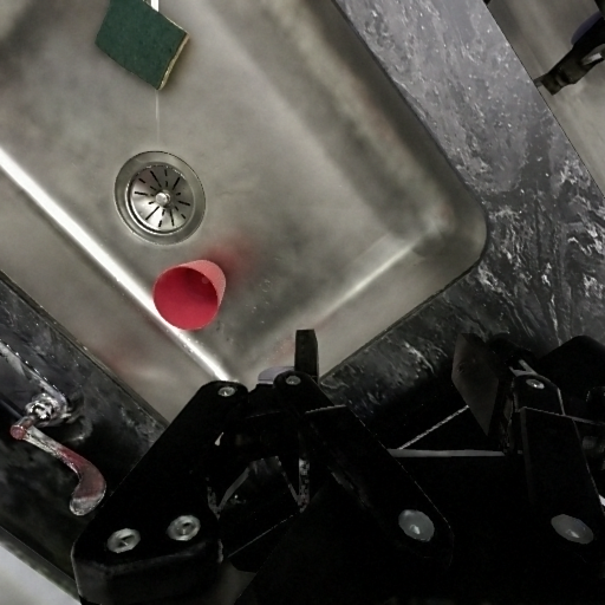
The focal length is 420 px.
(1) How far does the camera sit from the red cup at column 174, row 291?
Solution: 52.9 centimetres
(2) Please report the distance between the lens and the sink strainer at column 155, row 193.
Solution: 54.8 centimetres
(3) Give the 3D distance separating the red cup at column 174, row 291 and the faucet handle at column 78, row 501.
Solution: 25.1 centimetres
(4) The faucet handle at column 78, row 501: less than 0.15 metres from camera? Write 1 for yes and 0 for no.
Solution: 0
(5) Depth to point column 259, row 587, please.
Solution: 6.5 centimetres
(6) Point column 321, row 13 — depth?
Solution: 40.4 centimetres
